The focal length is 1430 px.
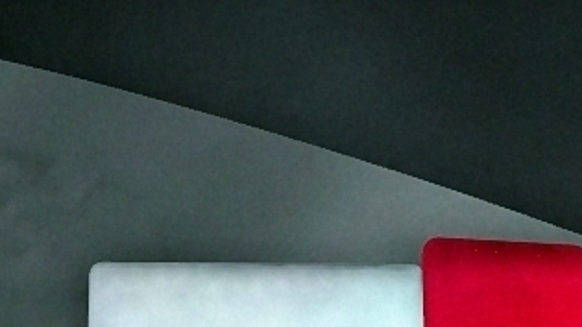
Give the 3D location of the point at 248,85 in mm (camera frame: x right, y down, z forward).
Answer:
(-6, -11, 207)

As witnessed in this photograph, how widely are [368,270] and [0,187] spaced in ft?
0.179

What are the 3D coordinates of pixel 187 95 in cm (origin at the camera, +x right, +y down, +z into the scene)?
(-1.5, -1.0, 20.7)

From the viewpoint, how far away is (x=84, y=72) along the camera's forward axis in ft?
0.681

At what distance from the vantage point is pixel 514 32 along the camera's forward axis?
0.209 metres

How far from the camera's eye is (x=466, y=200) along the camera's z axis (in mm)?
199

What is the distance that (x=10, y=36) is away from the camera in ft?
0.686

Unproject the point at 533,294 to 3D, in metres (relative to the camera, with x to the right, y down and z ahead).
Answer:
(0.031, 0.017, 0.182)

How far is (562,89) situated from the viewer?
20.7 centimetres

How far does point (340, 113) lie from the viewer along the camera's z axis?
0.678ft

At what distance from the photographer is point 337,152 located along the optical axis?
0.205m

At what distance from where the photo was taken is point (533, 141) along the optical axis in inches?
8.08

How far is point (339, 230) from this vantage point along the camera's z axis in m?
0.199
